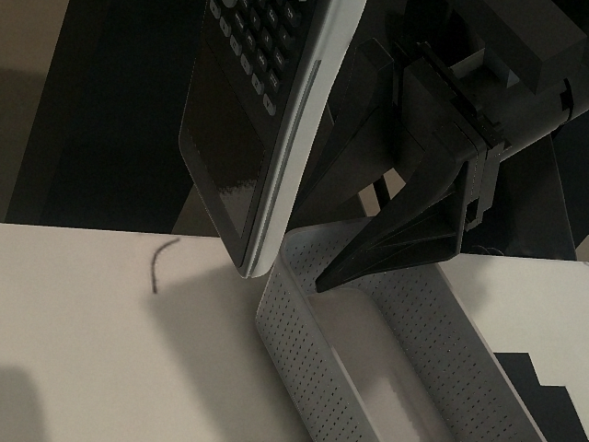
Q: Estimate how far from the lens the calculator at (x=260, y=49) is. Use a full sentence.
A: From the viewpoint of this photo, the calculator at (x=260, y=49) is 0.417 meters away.
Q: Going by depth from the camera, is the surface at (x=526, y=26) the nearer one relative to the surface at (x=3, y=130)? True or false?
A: true
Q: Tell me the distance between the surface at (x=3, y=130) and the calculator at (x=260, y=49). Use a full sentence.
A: A straight line from the surface at (x=3, y=130) to the calculator at (x=260, y=49) would be 1.343 meters long.
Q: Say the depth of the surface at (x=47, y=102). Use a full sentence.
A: Measured from the camera, the surface at (x=47, y=102) is 1.182 meters away.
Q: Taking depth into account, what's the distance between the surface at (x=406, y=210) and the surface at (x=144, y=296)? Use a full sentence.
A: The direct distance between the surface at (x=406, y=210) and the surface at (x=144, y=296) works out to 0.153 meters.
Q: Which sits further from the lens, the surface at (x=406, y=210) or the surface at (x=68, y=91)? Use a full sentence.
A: Between the surface at (x=68, y=91) and the surface at (x=406, y=210), the object deeper in the scene is the surface at (x=68, y=91).
